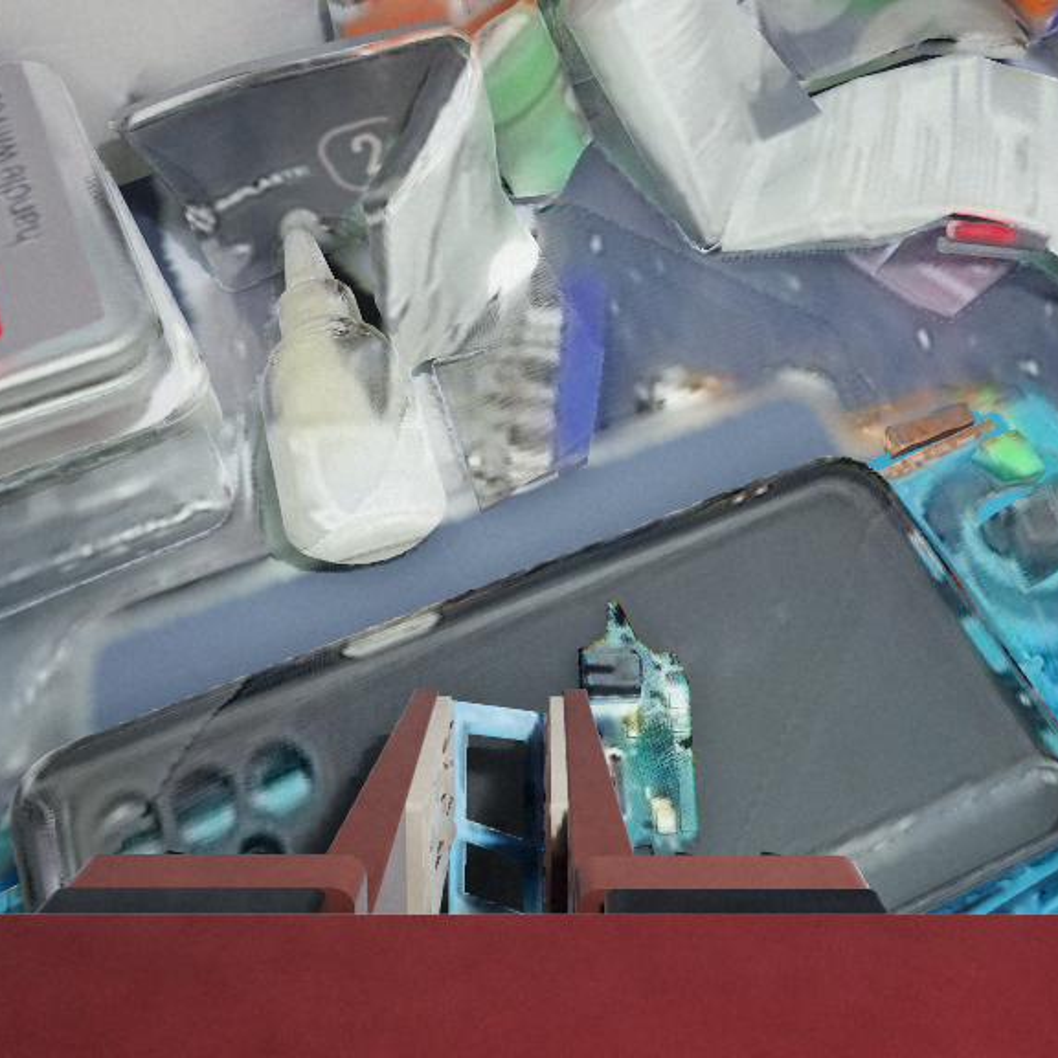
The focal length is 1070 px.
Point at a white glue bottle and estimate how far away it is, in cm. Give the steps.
Location: (335, 416)
Endpoints: (262, 415), (411, 374)
Size in the image = √((411 − 262)² + (415 − 374)²) = 155 px
Actual size ≈ 3.1 cm
Depth = focal length × actual size ÷ size in the image = 1070 × 3.1 ÷ 155 = 21.4 cm
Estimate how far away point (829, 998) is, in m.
0.07
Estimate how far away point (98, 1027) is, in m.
0.07
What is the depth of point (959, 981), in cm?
7.4
